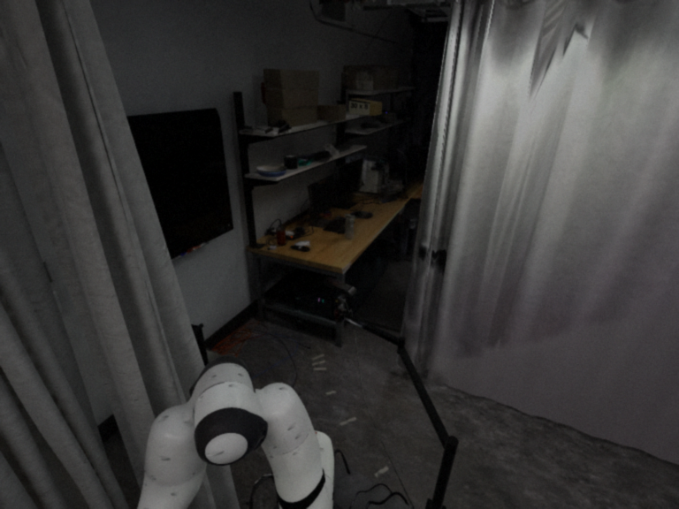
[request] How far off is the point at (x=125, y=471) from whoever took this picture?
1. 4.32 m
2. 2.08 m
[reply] 2. 2.08 m
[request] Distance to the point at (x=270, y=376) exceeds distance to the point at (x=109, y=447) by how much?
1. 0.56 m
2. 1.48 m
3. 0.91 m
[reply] 1. 0.56 m
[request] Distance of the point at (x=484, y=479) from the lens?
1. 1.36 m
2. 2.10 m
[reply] 2. 2.10 m
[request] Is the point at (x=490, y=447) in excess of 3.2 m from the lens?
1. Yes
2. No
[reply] 2. No
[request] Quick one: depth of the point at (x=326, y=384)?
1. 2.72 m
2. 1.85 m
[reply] 1. 2.72 m
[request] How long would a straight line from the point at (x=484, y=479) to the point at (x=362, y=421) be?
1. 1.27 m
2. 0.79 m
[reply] 2. 0.79 m
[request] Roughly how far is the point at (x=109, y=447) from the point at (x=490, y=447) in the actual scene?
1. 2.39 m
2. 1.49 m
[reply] 1. 2.39 m
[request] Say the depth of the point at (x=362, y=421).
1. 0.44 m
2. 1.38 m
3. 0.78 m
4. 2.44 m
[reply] 4. 2.44 m
